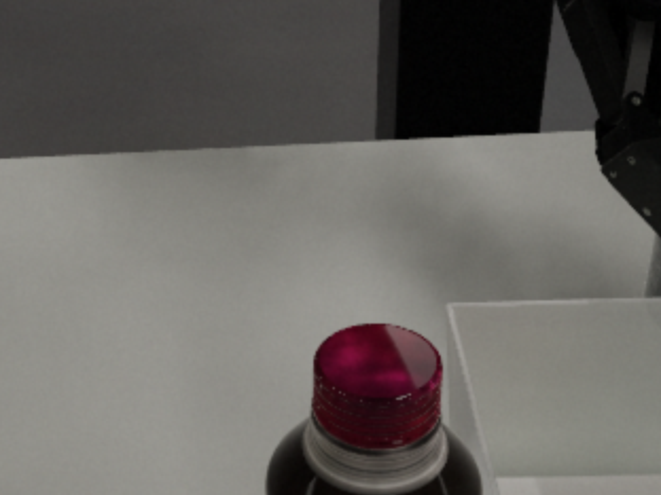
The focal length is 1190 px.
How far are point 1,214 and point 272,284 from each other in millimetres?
168

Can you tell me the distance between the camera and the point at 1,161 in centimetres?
70.7

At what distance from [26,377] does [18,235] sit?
0.408ft

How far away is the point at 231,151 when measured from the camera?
0.719 m

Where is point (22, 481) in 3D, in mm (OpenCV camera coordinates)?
(-126, 96, 481)

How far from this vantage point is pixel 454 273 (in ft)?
2.002

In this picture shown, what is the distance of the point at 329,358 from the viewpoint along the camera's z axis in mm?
336

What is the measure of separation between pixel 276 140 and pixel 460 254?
183.5cm

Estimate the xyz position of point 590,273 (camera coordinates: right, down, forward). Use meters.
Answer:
(0.131, 0.013, 0.611)

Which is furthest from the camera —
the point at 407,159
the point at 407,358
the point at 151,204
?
the point at 407,159

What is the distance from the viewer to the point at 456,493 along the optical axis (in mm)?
345

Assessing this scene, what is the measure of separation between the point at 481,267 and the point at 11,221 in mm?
257

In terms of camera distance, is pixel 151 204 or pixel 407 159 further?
pixel 407 159

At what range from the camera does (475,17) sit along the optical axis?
3.765 ft

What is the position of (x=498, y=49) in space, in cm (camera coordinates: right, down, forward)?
(16.3, -19.2, 116.8)

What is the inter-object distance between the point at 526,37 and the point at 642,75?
2.337ft

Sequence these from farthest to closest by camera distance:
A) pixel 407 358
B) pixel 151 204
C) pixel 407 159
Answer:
pixel 407 159 → pixel 151 204 → pixel 407 358

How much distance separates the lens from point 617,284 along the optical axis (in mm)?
604

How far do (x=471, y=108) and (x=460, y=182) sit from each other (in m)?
0.527

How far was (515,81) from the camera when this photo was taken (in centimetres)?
118.8

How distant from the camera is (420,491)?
0.338 m
